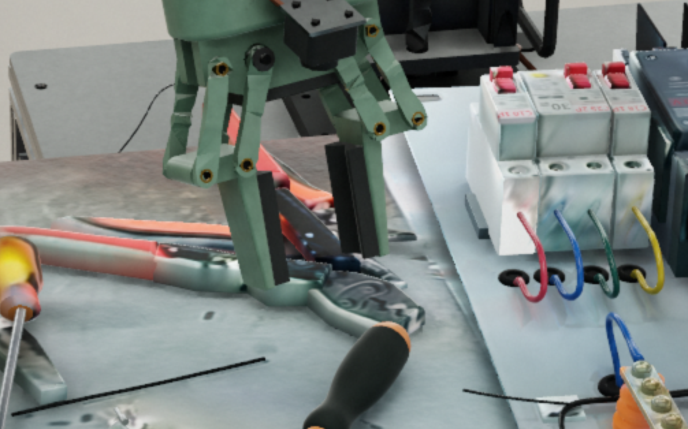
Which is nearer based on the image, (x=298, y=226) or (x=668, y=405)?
(x=668, y=405)

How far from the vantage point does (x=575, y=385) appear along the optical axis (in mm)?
1423

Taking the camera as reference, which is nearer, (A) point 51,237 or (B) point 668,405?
(B) point 668,405

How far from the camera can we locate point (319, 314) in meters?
1.49

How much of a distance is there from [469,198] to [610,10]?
0.91 metres

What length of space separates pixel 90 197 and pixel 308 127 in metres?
0.65

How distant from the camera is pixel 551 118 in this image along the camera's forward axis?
4.936 ft

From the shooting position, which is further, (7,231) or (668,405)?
(7,231)

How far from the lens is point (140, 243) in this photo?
1.52 metres

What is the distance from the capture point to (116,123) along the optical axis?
2261mm

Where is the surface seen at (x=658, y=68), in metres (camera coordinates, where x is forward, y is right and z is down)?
(1.555, 0.151, -0.070)

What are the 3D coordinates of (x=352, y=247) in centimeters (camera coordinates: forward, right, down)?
(142.5, 0.4, 1.5)

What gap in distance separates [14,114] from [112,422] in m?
0.97

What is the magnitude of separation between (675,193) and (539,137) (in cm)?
6.8

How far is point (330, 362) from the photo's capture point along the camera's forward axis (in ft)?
4.79

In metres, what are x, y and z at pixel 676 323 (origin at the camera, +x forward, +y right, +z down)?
(1.474, 0.151, 0.049)

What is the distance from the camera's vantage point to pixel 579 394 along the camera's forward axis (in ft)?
4.65

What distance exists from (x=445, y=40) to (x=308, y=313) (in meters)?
0.79

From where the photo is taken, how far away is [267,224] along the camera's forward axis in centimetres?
138.6

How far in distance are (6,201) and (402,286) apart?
208mm

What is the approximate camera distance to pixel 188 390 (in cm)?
143.5
